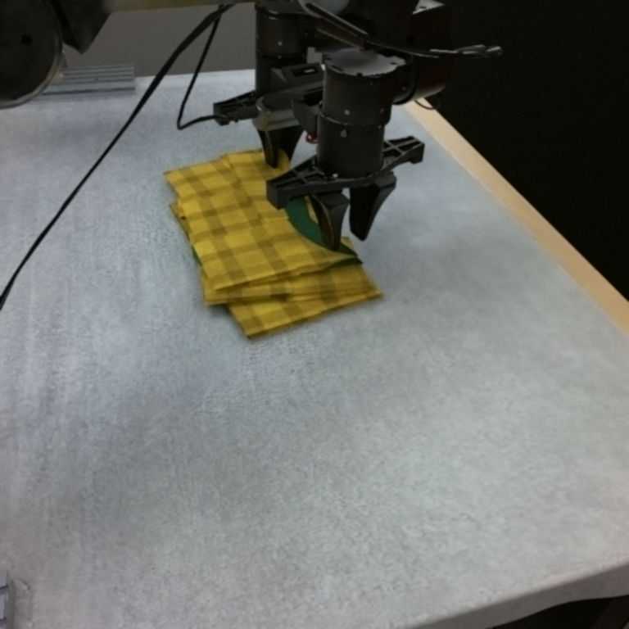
The depth gap between the point at (x=280, y=509) and the farther point at (x=320, y=110) is 3.6 in.
When the point at (x=24, y=56) and the point at (x=165, y=242) are compared by distance to the camera, the closer is the point at (x=24, y=56).
The picture puts the point at (x=510, y=323) at a depth of 23.4 in.
Measured from the camera, the point at (x=477, y=544) is 16.8 in away.
